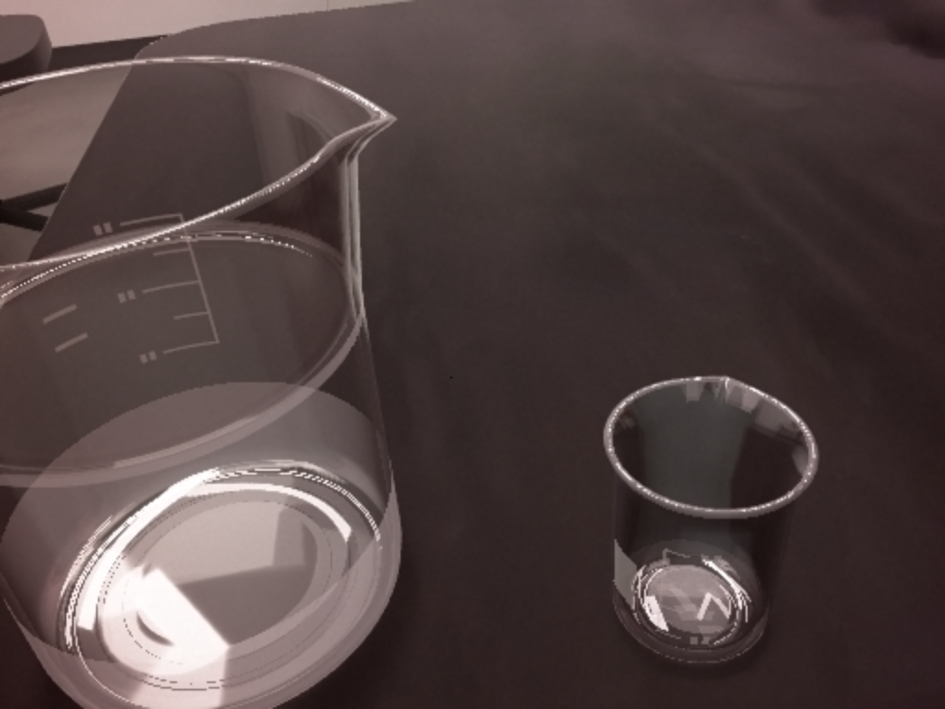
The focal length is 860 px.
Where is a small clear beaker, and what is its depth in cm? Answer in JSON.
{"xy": [669, 552], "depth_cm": 15.9}
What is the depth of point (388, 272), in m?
0.33
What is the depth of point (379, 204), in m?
0.37
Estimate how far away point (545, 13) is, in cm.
61.4
